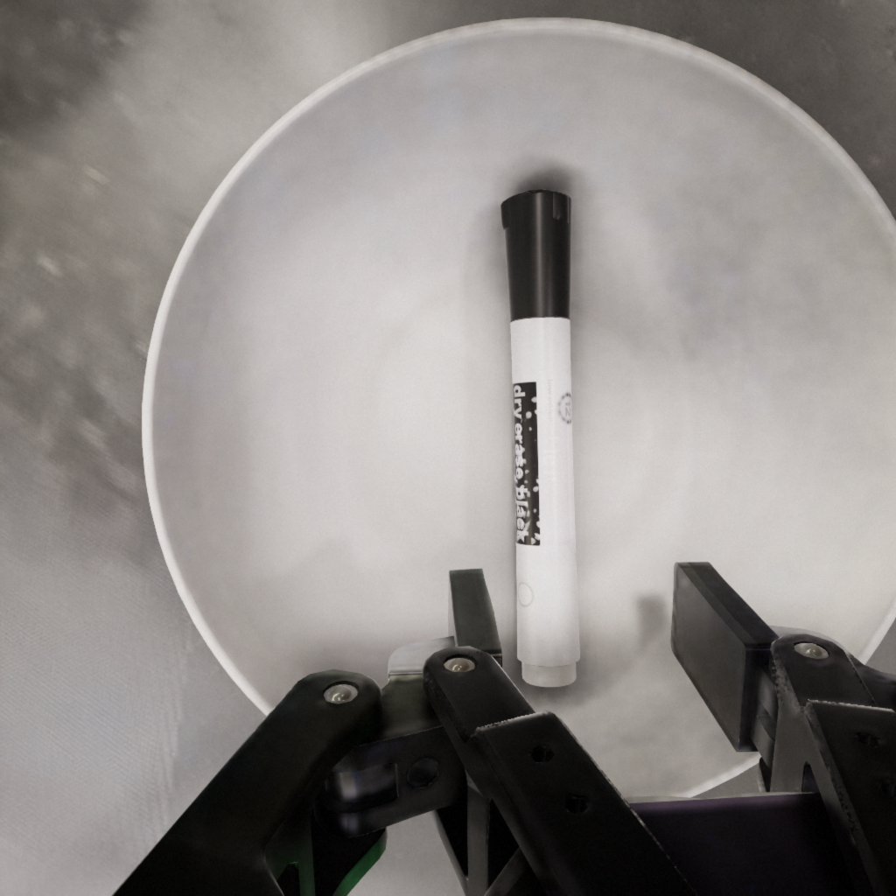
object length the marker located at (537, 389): 95 millimeters
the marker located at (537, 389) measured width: 15 millimeters
